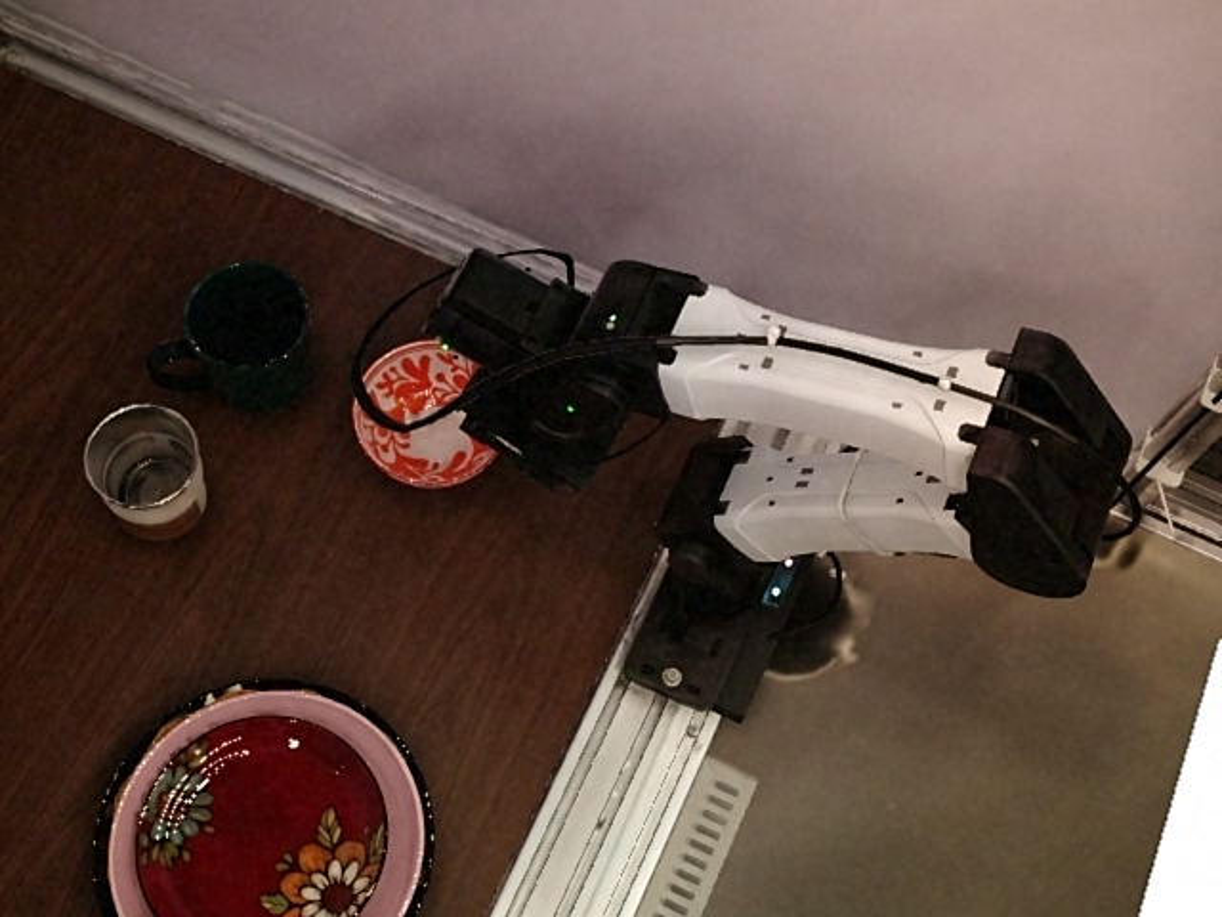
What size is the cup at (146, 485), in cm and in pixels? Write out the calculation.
Physical size ~ 10.1 cm
Opposite edges: (133, 405), (155, 540)
Apparent size = sqrt((155 - 133)**2 + (540 - 405)**2) = 137 px
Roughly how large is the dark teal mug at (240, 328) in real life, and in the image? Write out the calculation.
Physical size ~ 10.9 cm
Opposite edges: (219, 400), (261, 261)
Apparent size = sqrt((261 - 219)**2 + (400 - 261)**2) = 145 px
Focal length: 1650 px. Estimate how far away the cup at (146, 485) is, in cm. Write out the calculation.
Distance = focal length * physical size / apparent size = 1650 * 10.1 / 137 = 121.6 cm
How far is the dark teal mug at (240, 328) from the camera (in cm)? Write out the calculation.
Distance = focal length * physical size / apparent size = 1650 * 10.9 / 145 = 124.0 cm
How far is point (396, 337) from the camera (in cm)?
127.4
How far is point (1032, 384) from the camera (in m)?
0.877
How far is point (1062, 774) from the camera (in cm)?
118.0
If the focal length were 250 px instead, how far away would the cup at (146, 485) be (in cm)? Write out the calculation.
Distance = focal length * physical size / apparent size = 250 * 10.1 / 137 = 18.4 cm
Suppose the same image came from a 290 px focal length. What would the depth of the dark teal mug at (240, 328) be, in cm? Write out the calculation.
Distance = focal length * physical size / apparent size = 290 * 10.9 / 145 = 21.8 cm
